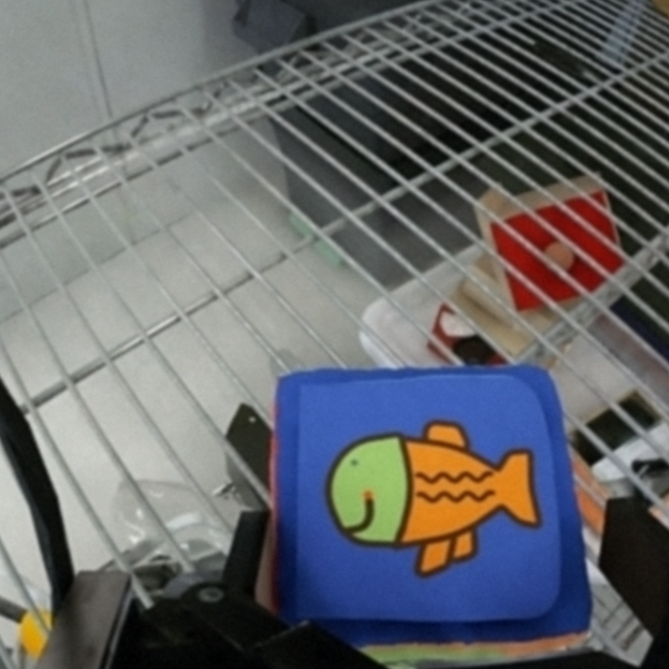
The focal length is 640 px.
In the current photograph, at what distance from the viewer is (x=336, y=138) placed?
95.9 centimetres

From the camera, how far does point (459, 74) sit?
853mm

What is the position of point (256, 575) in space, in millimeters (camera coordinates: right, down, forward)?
(-16, 47, 119)

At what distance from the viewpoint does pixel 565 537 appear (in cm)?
14.9

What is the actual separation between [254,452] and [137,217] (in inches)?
26.89

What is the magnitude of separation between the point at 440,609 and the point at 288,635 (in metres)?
0.058

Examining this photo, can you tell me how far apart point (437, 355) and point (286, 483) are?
635mm

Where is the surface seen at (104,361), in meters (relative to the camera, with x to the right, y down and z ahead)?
(-0.101, 0.012, 0.268)

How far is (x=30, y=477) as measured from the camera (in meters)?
0.092

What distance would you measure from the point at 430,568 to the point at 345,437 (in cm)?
4.0

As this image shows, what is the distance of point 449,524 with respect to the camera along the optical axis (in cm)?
14.7

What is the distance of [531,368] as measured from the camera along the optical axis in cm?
17.9

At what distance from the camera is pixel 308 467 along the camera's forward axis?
6.20 inches

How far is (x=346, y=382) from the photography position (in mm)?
175

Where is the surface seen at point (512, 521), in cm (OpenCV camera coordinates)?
(4.3, 4.6, 14.7)

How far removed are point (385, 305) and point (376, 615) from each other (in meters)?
0.679

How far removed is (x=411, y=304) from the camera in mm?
813

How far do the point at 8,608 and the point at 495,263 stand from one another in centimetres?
65.5
